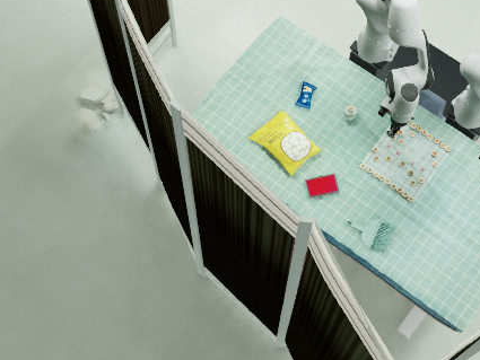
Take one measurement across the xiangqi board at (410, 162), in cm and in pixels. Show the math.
True size ~ 26.4 cm
Endpoints: (379, 139), (431, 177)
Apparent size = sqrt((431 - 379)**2 + (177 - 139)**2) = 64 px
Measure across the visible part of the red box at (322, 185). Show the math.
True size ~ 12.7 cm
Endpoints: (307, 189), (337, 182)
Apparent size = sqrt((337 - 307)**2 + (189 - 182)**2) = 31 px
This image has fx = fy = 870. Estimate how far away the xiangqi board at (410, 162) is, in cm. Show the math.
Depth = focal length * true size / apparent size = 870 * 26.4 / 64 = 358.9 cm
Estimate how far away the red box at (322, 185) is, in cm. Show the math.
Depth = focal length * true size / apparent size = 870 * 12.7 / 31 = 356.4 cm
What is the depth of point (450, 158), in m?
3.568
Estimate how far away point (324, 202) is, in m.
3.515
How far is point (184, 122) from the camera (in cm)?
256.9
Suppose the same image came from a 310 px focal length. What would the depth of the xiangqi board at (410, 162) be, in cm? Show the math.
Depth = focal length * true size / apparent size = 310 * 26.4 / 64 = 127.9 cm
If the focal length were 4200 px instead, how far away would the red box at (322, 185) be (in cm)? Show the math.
Depth = focal length * true size / apparent size = 4200 * 12.7 / 31 = 1720.6 cm
